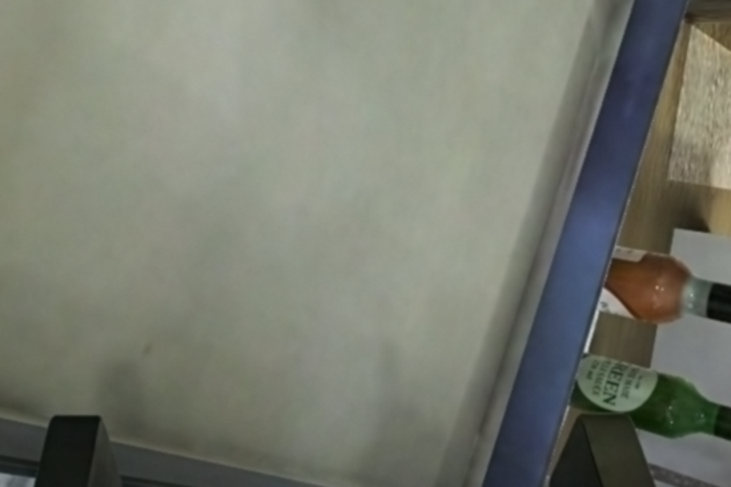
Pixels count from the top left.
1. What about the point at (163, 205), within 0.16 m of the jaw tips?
yes
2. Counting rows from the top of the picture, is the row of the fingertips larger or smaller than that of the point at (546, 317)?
larger
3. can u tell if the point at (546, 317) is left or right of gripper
right
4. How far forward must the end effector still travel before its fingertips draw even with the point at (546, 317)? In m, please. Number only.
0.136
